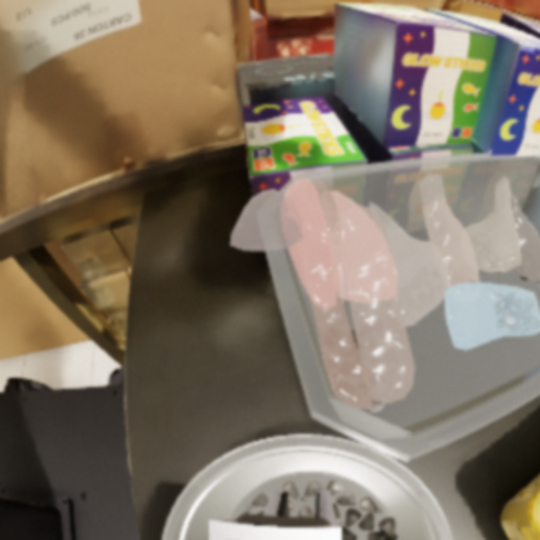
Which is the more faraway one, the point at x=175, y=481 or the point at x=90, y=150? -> point at x=90, y=150
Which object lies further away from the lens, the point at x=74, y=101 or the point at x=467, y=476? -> point at x=74, y=101
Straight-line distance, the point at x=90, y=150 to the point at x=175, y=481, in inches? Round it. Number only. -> 15
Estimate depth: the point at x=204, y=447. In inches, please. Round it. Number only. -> 7
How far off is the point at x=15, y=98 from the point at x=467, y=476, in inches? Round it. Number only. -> 22
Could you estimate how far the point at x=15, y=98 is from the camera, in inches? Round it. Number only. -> 11
